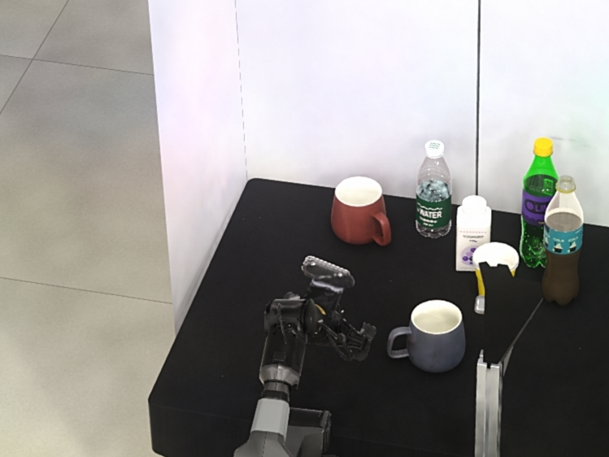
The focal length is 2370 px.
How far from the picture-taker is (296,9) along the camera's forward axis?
391.5cm

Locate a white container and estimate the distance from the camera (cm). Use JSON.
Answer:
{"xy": [476, 222], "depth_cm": 388.5}

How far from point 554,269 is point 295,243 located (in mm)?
464

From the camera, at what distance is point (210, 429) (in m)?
3.714

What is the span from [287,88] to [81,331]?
1.159 m

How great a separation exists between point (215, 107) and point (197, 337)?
387 millimetres

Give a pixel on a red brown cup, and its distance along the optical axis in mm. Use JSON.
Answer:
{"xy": [358, 211], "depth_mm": 3955}

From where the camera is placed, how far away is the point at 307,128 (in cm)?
406.6

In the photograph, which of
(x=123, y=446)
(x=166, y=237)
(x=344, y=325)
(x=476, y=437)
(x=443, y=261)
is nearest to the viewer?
(x=476, y=437)

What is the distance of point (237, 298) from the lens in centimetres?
391.0

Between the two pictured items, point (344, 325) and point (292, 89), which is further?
point (292, 89)

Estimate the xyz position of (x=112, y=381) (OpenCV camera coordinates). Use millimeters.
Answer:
(-395, 315, 4868)

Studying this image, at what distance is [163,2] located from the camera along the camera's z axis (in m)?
3.545

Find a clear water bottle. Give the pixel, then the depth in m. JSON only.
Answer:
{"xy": [431, 176], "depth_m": 3.937}

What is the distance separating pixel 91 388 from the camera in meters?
4.854

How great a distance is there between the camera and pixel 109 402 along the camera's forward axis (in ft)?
15.814

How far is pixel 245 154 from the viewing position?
413.8 centimetres

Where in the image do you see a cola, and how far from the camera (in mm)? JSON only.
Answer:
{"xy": [565, 284], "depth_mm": 3839}

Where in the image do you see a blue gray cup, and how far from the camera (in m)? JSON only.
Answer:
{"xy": [439, 324], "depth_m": 3.795}

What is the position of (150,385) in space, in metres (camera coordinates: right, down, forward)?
(-0.317, 0.323, 4.855)

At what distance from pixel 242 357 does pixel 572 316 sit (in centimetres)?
54.1

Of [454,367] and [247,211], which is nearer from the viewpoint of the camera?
[454,367]
